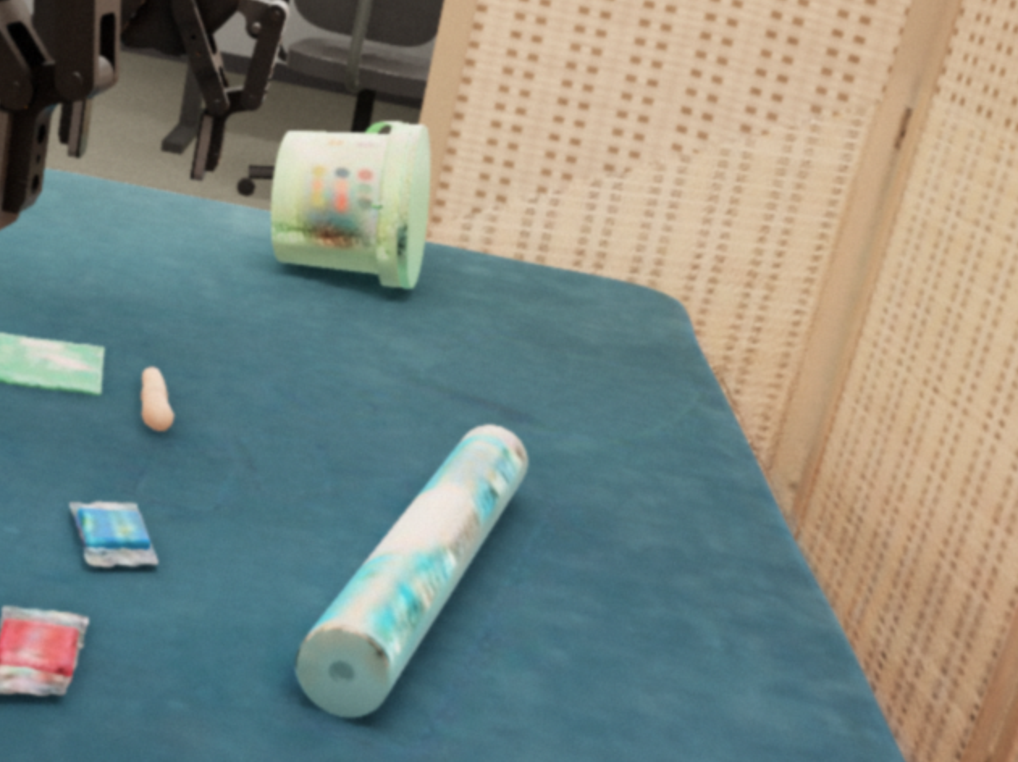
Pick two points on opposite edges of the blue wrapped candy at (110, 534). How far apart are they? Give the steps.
Real size ≈ 3.7 cm
Edges: (79, 534), (148, 534)
Size in the image = 148 - 79 = 69 px
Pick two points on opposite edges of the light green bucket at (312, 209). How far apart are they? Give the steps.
Real size ≈ 12.2 cm
Edges: (333, 267), (345, 132)
Size in the image = √((345 - 333)² + (267 - 132)²) = 136 px
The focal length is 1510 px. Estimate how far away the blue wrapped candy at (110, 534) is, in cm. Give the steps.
Distance = focal length · real size / size in the image = 1510 · 3.7 / 69 = 81.0 cm
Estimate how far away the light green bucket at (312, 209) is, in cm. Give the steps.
Distance = focal length · real size / size in the image = 1510 · 12.2 / 136 = 135.5 cm
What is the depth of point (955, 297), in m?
1.335
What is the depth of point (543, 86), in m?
1.558
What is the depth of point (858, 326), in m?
1.532
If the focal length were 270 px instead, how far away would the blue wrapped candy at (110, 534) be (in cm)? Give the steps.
Distance = focal length · real size / size in the image = 270 · 3.7 / 69 = 14.5 cm
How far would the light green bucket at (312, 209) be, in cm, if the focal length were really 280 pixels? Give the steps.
Distance = focal length · real size / size in the image = 280 · 12.2 / 136 = 25.1 cm
